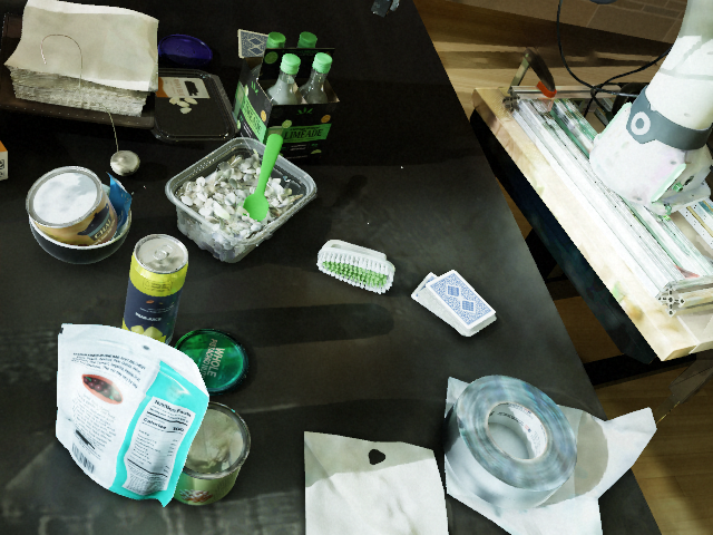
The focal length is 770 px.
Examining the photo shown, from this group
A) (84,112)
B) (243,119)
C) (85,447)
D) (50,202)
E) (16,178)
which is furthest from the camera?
(243,119)

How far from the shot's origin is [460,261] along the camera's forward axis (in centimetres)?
115.3

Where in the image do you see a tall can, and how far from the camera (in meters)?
[159, 295], 0.807 meters

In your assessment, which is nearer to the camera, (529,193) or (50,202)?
(50,202)

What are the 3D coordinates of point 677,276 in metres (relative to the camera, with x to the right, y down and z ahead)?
(0.475, 0.014, 1.140)

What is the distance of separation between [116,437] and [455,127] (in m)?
0.89

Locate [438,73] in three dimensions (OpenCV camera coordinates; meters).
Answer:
(0.159, -0.378, 1.500)

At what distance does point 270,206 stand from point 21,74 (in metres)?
0.37

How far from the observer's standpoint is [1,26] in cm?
119.5

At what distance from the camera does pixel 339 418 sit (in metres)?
0.91

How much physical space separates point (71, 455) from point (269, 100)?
0.55 meters

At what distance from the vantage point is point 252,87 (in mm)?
1123

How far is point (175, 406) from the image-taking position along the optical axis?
0.68 meters

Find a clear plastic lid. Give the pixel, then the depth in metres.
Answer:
[196,83], 1.241 metres

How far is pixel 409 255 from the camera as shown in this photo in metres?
1.13

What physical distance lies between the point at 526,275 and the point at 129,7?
814 millimetres

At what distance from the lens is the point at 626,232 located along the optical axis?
3.881ft

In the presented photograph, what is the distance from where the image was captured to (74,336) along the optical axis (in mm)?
665

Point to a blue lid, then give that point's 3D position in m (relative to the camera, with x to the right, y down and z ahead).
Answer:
(187, 46), at (-0.283, -0.371, 1.295)

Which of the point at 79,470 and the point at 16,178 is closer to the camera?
the point at 79,470
